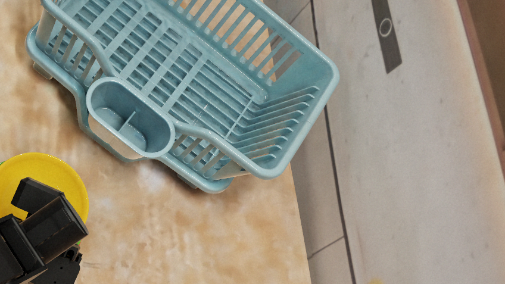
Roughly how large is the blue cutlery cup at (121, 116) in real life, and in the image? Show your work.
True size ≈ 14.7 cm
Endpoints: (88, 90), (166, 152)
Size in pixels = √((166 − 88)² + (152 − 90)²) = 100 px
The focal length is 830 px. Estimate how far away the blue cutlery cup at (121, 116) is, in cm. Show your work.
Distance = focal length × true size / size in pixels = 830 × 14.7 / 100 = 122.0 cm
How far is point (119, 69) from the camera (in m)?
1.36
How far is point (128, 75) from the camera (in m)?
1.36
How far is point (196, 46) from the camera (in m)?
1.44
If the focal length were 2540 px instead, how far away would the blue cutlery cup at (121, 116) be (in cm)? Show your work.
Distance = focal length × true size / size in pixels = 2540 × 14.7 / 100 = 373.4 cm
